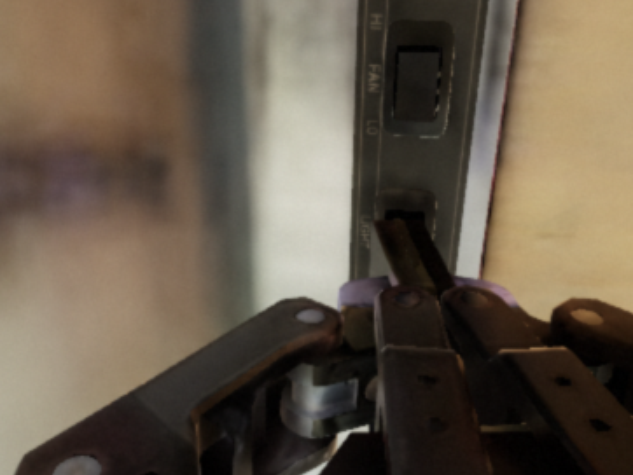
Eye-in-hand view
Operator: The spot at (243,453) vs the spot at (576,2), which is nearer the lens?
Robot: the spot at (243,453)
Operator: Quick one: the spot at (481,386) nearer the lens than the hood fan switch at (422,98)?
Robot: yes
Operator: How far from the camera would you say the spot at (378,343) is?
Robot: approximately 0.114 m
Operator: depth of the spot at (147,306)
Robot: approximately 0.160 m
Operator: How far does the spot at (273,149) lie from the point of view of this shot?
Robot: approximately 0.182 m
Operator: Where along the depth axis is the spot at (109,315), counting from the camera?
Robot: approximately 0.149 m
